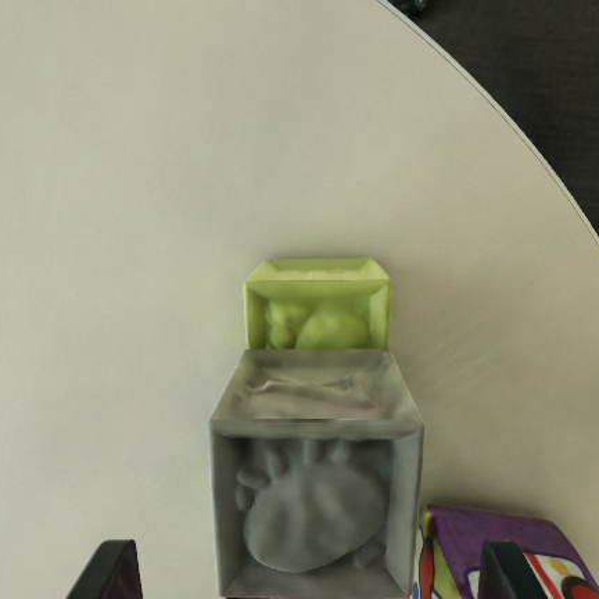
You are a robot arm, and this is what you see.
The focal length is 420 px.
1. How far must I push the gripper forward so the fingertips line up with the yellow-green block at pixel column 276, row 322 (cm)? Roughly is fine. Digits only.
6
2. How much more must the gripper move forward for its fingers to be level with the point at column 186, row 239 (cm)? Roughly is fine. Digits only.
12
3. Say how far the tool tip is from the grey block at pixel column 279, row 505. Measure in cm. Roughly is fine. Digits only.
1
4. How far apart sideways are the gripper tips and the point at column 186, row 239, and in what direction (cm)? Roughly is fine. Digits only. Use signs: + is left.
6
5. What is the projected distance from the fingertips to the point at column 552, row 408 along the approach direction (cm)? Roughly is fine. Digits only.
12
